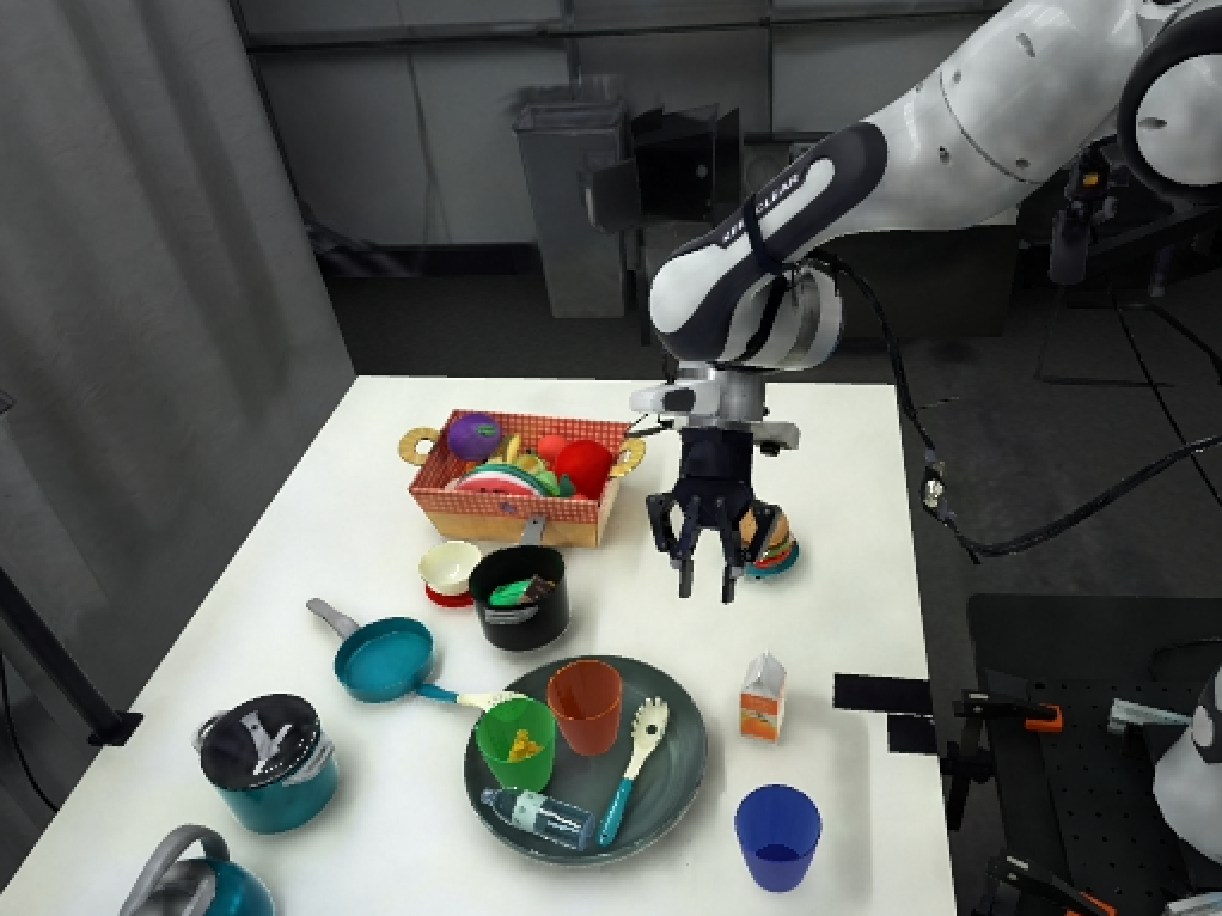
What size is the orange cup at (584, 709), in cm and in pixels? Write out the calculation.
Physical size ~ 9.7 cm
Opposite edges: (584, 660), (584, 755)
Size in the image = 755 - 660 = 95 px
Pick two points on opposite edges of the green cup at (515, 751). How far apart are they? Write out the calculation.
Physical size ~ 8.7 cm
Opposite edges: (515, 698), (515, 786)
Size in the image = 786 - 698 = 88 px
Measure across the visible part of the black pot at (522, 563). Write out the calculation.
Physical size ~ 11.2 cm
Opposite edges: (473, 604), (566, 571)
Size in the image = sqrt((566 - 473)**2 + (604 - 571)**2) = 99 px
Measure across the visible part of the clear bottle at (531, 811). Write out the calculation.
Physical size ~ 11.8 cm
Opposite edges: (482, 794), (592, 834)
Size in the image = sqrt((592 - 482)**2 + (834 - 794)**2) = 117 px
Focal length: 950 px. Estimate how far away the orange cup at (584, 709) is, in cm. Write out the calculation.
Distance from the camera = focal length * physical size / size in the image = 950 * 9.7 / 95 = 97.0 cm
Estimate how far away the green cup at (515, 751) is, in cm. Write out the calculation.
Distance from the camera = focal length * physical size / size in the image = 950 * 8.7 / 88 = 93.9 cm
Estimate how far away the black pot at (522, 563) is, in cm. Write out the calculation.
Distance from the camera = focal length * physical size / size in the image = 950 * 11.2 / 99 = 107.5 cm
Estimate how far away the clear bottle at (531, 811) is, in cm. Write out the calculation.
Distance from the camera = focal length * physical size / size in the image = 950 * 11.8 / 117 = 95.8 cm
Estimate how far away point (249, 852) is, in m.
0.949
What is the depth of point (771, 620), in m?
1.156
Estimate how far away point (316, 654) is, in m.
1.151
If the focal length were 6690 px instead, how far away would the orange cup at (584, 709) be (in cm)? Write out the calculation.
Distance from the camera = focal length * physical size / size in the image = 6690 * 9.7 / 95 = 683.1 cm
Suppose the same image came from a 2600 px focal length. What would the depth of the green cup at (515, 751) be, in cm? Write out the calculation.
Distance from the camera = focal length * physical size / size in the image = 2600 * 8.7 / 88 = 257.0 cm
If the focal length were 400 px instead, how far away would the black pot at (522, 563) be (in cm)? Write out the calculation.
Distance from the camera = focal length * physical size / size in the image = 400 * 11.2 / 99 = 45.3 cm
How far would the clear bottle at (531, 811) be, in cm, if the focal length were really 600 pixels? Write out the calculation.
Distance from the camera = focal length * physical size / size in the image = 600 * 11.8 / 117 = 60.5 cm
